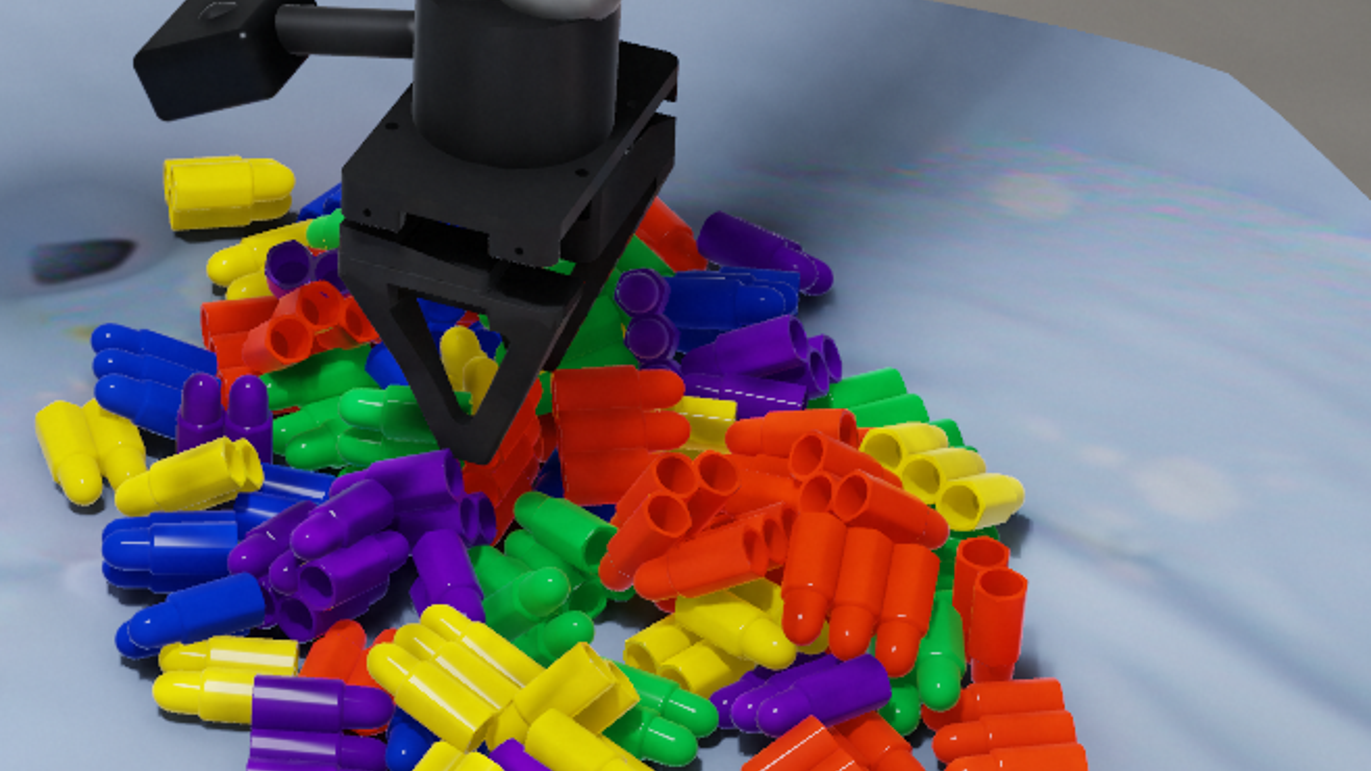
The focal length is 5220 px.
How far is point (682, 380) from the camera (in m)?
1.536
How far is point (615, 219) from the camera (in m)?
1.463
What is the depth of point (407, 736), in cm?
142.8
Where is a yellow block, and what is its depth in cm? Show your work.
Position in the image: (111, 449)
Edge pixels: (48, 466), (131, 421)
Span in the image = √((131 − 48)² + (466 − 421)²) = 94 px
Physical span ≈ 2.9 cm
Distance from the camera = focal length × physical span ÷ span in the image = 5220 × 2.9 ÷ 94 = 161.0 cm
